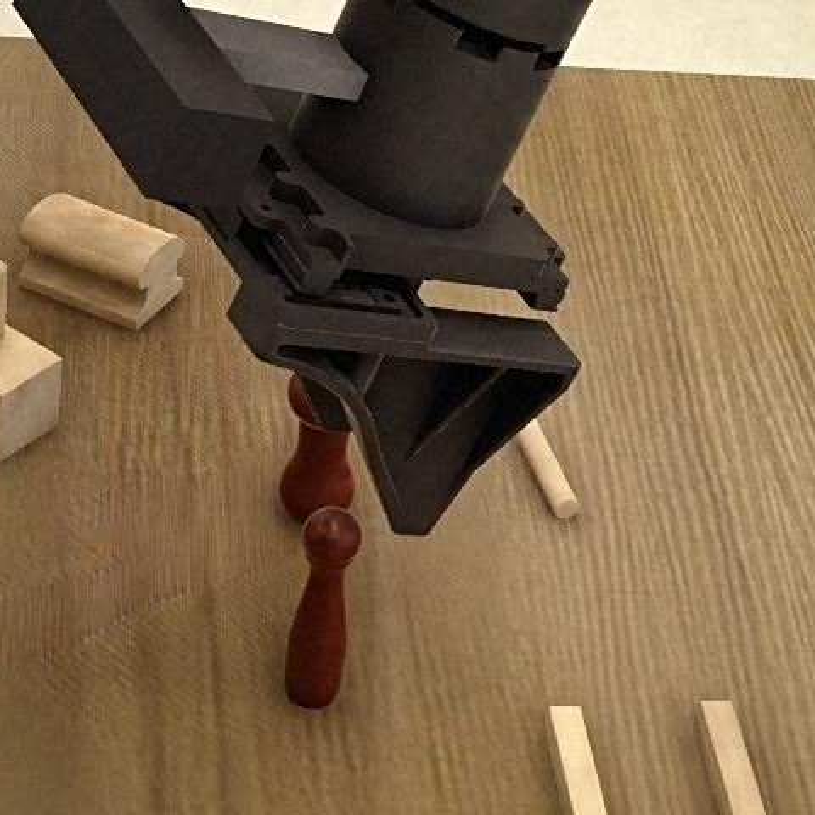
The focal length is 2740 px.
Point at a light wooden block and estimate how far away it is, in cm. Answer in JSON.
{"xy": [94, 248], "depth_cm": 97.0}
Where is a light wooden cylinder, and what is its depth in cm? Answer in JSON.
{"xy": [540, 459], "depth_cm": 94.0}
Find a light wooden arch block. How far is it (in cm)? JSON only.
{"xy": [5, 420], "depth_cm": 90.6}
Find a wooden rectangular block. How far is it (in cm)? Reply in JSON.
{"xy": [574, 776], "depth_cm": 82.0}
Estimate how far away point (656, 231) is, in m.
1.073
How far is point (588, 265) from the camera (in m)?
1.049
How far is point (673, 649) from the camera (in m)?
0.885
